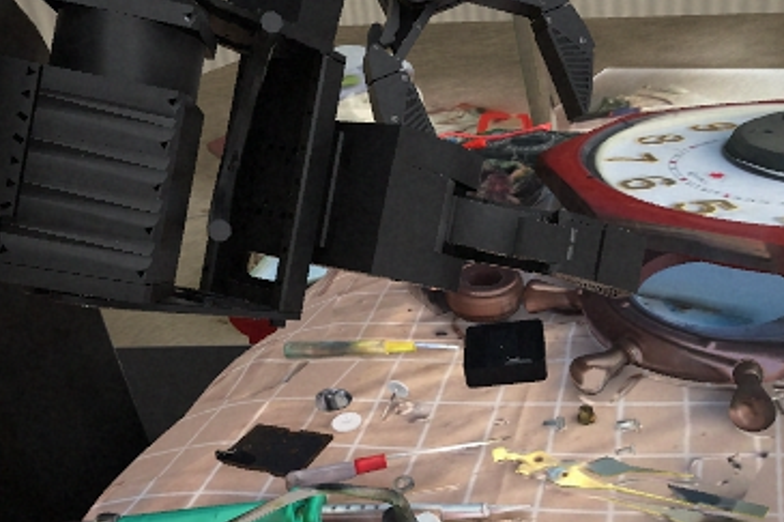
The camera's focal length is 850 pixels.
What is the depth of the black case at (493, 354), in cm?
60.9
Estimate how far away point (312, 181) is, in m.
0.30
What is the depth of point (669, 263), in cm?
65.4
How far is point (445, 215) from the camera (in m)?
0.32
